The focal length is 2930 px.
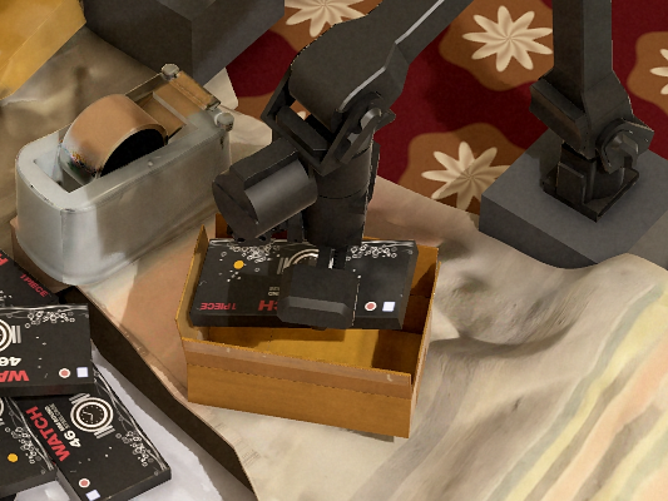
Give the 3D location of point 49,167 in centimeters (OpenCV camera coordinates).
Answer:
(-25.1, -7.4, 258.7)

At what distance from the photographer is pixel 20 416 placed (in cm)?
256.0

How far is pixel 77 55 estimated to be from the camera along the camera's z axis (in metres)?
2.865

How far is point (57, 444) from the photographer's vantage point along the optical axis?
256.1cm

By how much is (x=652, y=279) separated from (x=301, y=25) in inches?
22.20

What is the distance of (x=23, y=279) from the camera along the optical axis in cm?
265.0

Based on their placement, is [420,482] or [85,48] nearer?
[420,482]

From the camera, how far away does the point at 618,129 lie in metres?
2.512

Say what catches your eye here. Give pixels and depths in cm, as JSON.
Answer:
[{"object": "watch box", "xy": [14, 343], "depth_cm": 254.8}, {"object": "grey tape dispenser", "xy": [135, 160], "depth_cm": 256.7}]

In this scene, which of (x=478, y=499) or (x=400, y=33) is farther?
(x=478, y=499)

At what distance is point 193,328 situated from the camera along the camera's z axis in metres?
2.485

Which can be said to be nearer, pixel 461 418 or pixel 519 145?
pixel 461 418

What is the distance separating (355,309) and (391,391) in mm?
81

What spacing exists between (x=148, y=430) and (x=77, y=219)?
0.204 m

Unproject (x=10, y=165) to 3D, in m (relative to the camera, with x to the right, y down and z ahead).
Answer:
(-0.305, -0.080, 2.768)

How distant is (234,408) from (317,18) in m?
0.568

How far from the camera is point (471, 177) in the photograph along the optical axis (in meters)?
2.804

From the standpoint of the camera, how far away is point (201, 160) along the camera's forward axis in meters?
2.594
